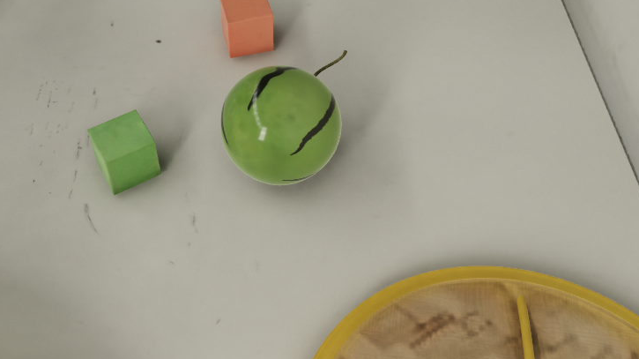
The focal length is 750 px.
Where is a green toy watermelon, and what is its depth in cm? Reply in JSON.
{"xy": [291, 135], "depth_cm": 43.7}
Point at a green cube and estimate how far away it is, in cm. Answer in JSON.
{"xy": [131, 168], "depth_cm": 48.5}
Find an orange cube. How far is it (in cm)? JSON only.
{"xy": [254, 30], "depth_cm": 55.8}
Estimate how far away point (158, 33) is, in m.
0.60
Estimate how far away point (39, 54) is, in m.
0.59
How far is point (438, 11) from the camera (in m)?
0.59
